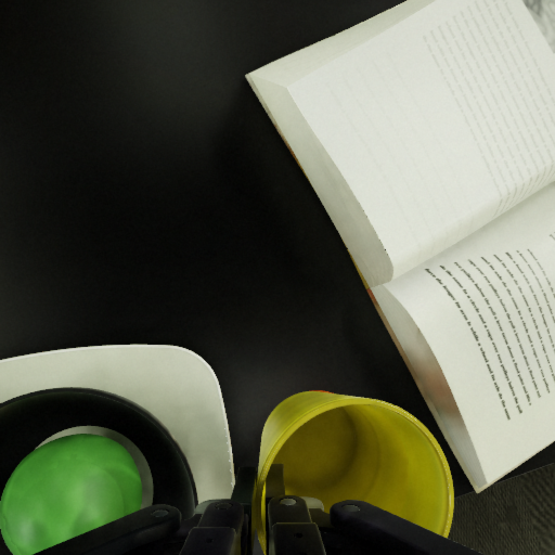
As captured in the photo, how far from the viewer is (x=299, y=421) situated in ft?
0.568

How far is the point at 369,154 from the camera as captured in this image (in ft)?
0.988

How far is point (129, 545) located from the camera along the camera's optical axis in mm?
123

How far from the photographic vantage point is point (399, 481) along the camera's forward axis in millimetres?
212

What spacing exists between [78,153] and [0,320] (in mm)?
135

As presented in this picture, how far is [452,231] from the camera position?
12.27 inches

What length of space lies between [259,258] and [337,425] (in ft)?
0.500

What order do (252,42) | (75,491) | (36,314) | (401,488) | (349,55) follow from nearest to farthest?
(401,488) → (75,491) → (349,55) → (36,314) → (252,42)

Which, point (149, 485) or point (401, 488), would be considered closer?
point (401, 488)

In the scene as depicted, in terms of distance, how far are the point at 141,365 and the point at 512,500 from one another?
1.172 m

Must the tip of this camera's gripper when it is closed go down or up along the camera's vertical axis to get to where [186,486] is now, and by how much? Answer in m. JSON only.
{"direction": "down", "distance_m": 0.057}

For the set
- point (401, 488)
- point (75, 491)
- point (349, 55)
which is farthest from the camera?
point (349, 55)

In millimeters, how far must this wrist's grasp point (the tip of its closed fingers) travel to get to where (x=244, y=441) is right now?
175

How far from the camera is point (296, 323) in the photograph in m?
0.364

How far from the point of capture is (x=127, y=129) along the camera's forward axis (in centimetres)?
35.5

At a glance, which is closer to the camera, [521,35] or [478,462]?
[521,35]

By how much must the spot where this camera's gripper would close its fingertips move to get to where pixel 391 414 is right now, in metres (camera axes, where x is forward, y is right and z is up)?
(0.005, 0.053, 0.030)

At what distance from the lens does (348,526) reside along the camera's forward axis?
0.129 meters

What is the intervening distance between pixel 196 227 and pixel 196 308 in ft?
0.206

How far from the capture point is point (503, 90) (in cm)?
31.9

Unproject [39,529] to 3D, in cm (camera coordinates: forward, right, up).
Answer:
(25.2, -13.0, -13.7)

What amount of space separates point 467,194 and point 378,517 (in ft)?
0.791

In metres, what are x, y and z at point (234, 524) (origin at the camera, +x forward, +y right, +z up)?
(0.129, -0.012, -0.069)

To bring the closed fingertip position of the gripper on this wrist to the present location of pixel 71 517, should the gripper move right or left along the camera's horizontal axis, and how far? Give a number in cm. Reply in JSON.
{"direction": "left", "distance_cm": 10.8}

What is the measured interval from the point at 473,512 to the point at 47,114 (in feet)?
4.072

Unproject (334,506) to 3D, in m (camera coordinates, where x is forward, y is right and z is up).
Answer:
(0.137, 0.017, -0.068)

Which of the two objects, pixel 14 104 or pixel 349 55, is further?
pixel 14 104
